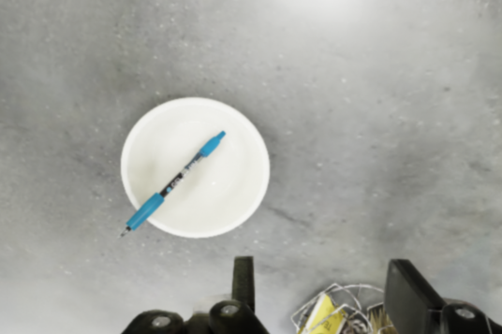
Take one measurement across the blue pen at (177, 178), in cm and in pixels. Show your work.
True span ~ 14.3 cm
Endpoints: (117, 239), (225, 131)
Span in pixels = sqrt((225 - 117)**2 + (239 - 131)**2) = 153 px
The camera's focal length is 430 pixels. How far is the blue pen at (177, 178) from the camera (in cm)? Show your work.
Distance = focal length * true span / span in pixels = 430 * 14.3 / 153 = 40.2 cm
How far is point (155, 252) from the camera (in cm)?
48.6
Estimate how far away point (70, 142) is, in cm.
42.3
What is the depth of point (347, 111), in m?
0.431
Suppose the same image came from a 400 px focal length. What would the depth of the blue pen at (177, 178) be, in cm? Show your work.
Distance = focal length * true span / span in pixels = 400 * 14.3 / 153 = 37.4 cm
